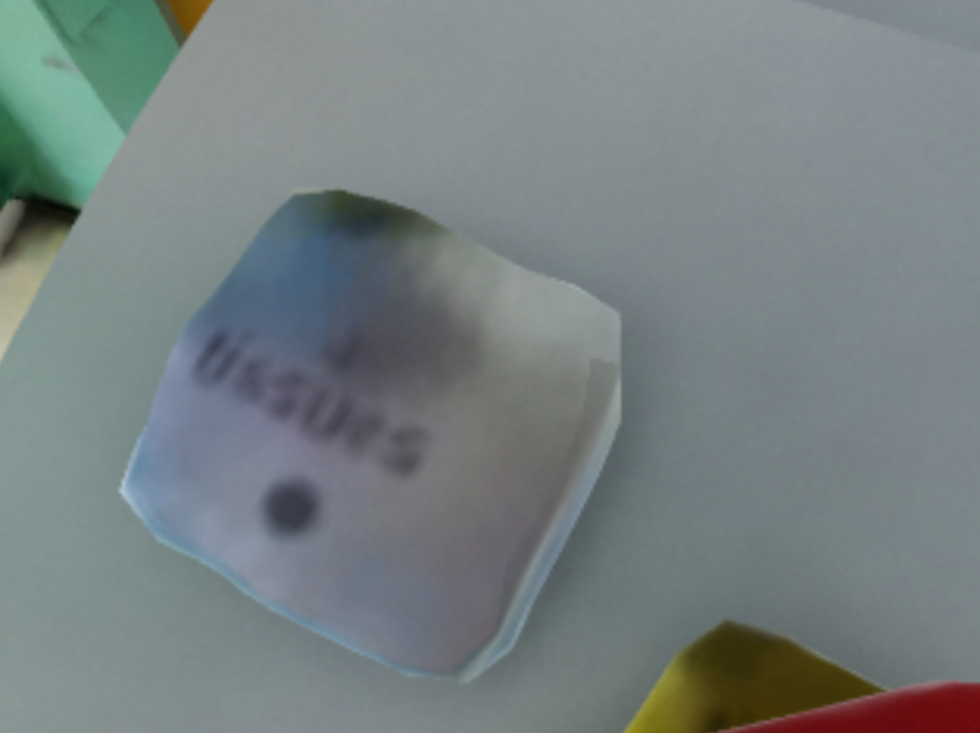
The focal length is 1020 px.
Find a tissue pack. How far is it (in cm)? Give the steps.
Pixel: (401, 394)
Edge pixels: (184, 328), (573, 523)
Size in pixels = √((573 − 184)² + (523 − 328)²) = 435 px
Physical size ≈ 10.9 cm
Distance from the camera = focal length × physical size ÷ size in pixels = 1020 × 10.9 ÷ 435 = 25.6 cm
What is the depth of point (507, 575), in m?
0.221
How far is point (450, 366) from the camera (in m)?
0.236
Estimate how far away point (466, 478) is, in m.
0.226
